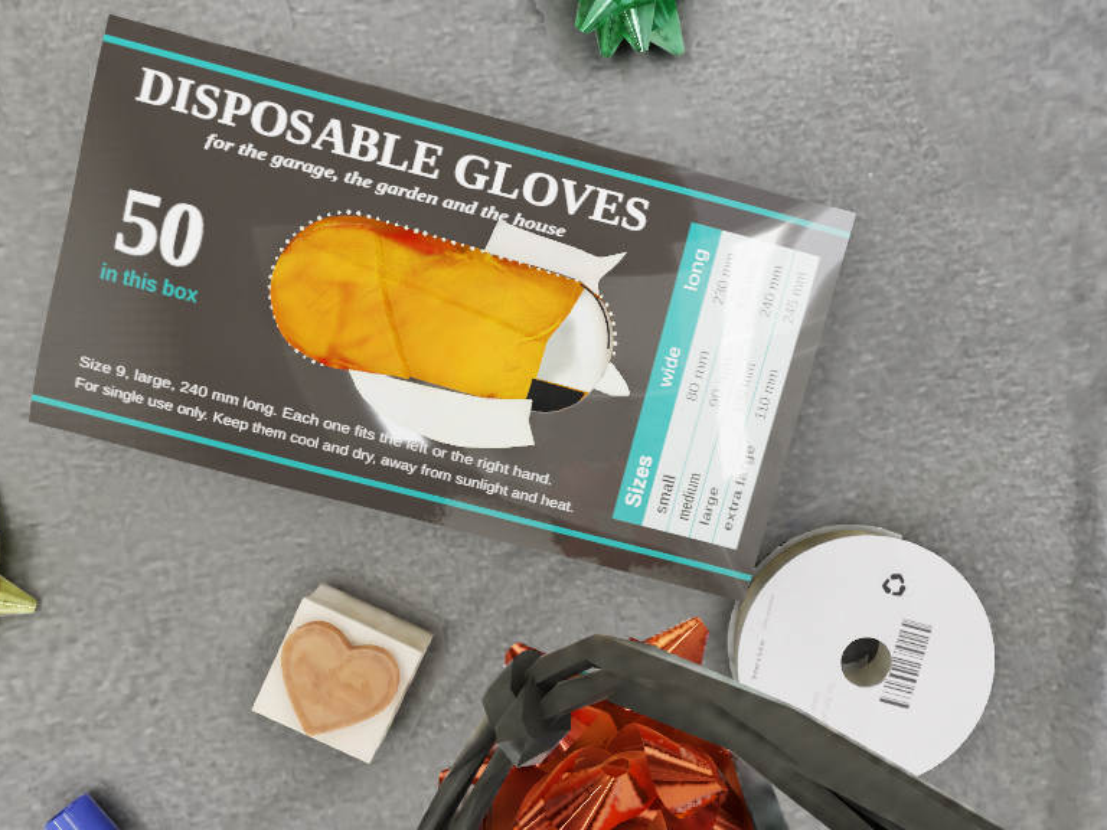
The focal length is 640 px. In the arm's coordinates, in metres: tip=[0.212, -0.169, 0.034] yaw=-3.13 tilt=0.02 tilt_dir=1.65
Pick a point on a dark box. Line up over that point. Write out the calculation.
Dark box: pixel (763, 281)
Spot straight below the gripper: (607, 586)
Offset right in the picture: about 0.049 m
Offset up in the picture: about 0.118 m
Picture right, in the arm's axes = (cos(yaw), sin(yaw)) = (cos(-3.13), sin(-3.13)) = (-1.000, -0.012)
Picture up, in the arm's axes = (-sin(yaw), cos(yaw)) = (0.012, -1.000)
Move = offset right * picture right + offset up * picture up = 0.049 * (-1.000, -0.012) + 0.118 * (0.012, -1.000) = (-0.048, -0.119) m
New position = tip + move = (0.212, -0.169) + (-0.048, -0.119) = (0.164, -0.288) m
Distance to move = sqrt((-0.048)^2 + (-0.119)^2) = 0.128 m
Lined up already (within 0.02 m)? 0.128 >= 0.02, so no
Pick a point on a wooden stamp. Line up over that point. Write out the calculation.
Wooden stamp: pixel (325, 698)
Spot straight below the gripper: (607, 586)
Offset right in the picture: about -0.108 m
Offset up in the picture: about -0.036 m
Picture right, in the arm's axes = (cos(yaw), sin(yaw)) = (cos(-3.13), sin(-3.13)) = (-1.000, -0.012)
Picture up, in the arm's axes = (-sin(yaw), cos(yaw)) = (0.012, -1.000)
Move = offset right * picture right + offset up * picture up = -0.108 * (-1.000, -0.012) + (-0.036) * (0.012, -1.000) = (0.108, 0.037) m
New position = tip + move = (0.212, -0.169) + (0.108, 0.037) = (0.320, -0.132) m
Distance to move = sqrt(0.108^2 + 0.037^2) = 0.114 m
Lined up already (within 0.02 m)? 0.114 >= 0.02, so no
